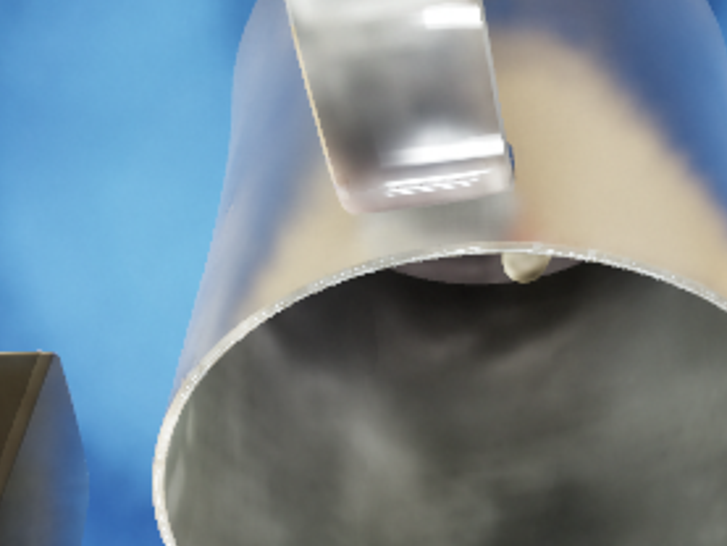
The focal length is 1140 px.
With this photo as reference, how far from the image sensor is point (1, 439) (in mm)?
107

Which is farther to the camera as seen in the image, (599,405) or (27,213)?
(27,213)

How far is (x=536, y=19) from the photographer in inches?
4.91

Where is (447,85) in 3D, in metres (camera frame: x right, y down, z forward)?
(0.007, -0.015, 0.089)

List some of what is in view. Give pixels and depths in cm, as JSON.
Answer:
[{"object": "silver jug", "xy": [402, 518], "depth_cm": 15.6}]

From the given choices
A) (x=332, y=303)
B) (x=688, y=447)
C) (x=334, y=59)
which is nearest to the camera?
(x=334, y=59)

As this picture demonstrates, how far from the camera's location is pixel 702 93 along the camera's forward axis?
0.434 ft

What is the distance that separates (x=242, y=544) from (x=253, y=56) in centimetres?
6.3

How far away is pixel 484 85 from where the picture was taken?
8.8 cm

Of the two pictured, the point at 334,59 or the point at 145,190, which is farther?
the point at 145,190

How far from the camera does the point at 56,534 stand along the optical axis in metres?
0.11

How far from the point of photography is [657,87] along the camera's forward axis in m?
0.12

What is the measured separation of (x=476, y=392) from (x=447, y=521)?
0.03 metres

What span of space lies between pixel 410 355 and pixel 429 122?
0.318 ft

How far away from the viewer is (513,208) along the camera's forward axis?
0.319 ft

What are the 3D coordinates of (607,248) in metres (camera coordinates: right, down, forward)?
(0.020, -0.002, 0.094)

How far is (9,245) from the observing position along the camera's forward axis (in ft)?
0.68

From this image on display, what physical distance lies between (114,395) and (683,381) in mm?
118
